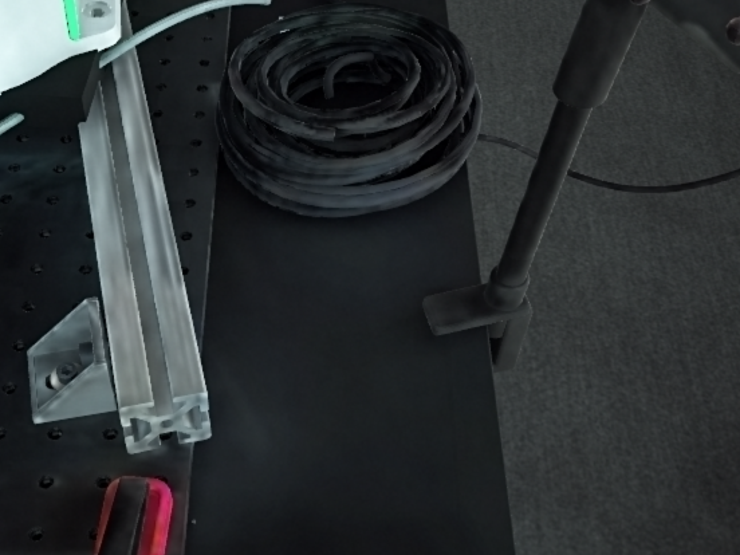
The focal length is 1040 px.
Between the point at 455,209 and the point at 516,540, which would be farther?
the point at 516,540

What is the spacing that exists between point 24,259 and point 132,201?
0.066m

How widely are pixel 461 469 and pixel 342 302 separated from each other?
0.385 ft

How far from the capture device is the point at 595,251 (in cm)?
174.2

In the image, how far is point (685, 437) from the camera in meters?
1.511

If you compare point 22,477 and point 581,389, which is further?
point 581,389

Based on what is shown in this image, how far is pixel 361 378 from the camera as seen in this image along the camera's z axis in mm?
532

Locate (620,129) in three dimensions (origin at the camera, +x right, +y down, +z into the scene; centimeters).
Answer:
(47.2, -28.0, 195.2)

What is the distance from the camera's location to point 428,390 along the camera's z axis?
53.0 cm

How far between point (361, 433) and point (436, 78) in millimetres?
247

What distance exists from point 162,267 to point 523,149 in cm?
25.7

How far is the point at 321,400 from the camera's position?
522mm

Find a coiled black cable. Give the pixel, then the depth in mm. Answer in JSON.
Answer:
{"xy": [315, 176], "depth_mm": 591}

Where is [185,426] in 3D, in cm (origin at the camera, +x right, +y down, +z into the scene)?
(-8.5, 6.9, 47.7)

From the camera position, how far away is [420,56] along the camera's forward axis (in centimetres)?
65.8

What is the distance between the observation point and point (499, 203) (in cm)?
180.1

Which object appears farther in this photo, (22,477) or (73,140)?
(73,140)

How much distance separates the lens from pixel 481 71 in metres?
2.037
